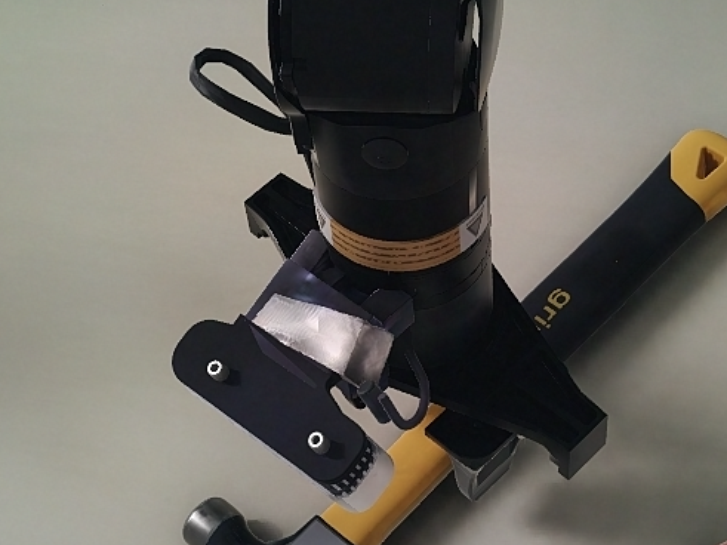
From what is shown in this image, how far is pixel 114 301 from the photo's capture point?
0.758 m

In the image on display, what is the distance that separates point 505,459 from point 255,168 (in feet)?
0.671

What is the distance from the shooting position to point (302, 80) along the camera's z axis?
47.4 centimetres

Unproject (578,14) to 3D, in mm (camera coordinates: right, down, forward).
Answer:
(103, -124, 803)

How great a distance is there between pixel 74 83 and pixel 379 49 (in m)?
0.402

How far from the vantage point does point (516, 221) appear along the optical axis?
2.440 ft

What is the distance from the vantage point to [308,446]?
0.525 meters

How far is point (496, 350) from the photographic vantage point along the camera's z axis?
1.941 feet

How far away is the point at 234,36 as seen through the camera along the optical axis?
2.735ft

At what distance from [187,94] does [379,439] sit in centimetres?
21.9

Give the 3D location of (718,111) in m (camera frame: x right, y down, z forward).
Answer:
(0.160, -0.072, 0.757)

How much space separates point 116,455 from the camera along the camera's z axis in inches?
28.11

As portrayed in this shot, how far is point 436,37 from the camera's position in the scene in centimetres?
45.9

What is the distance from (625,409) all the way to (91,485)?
0.741 feet

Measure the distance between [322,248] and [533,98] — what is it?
0.251m

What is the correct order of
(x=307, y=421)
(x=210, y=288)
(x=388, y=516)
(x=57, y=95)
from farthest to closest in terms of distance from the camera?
(x=57, y=95), (x=210, y=288), (x=388, y=516), (x=307, y=421)

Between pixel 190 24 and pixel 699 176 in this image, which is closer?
pixel 699 176

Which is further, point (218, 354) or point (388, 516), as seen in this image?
point (388, 516)

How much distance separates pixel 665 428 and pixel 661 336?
4.3 centimetres

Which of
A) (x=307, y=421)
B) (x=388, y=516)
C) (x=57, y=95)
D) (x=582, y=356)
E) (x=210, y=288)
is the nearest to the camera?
(x=307, y=421)

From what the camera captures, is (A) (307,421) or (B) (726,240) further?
(B) (726,240)

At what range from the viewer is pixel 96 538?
27.32 inches

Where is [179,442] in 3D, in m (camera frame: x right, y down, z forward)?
(-0.078, 0.072, 0.712)
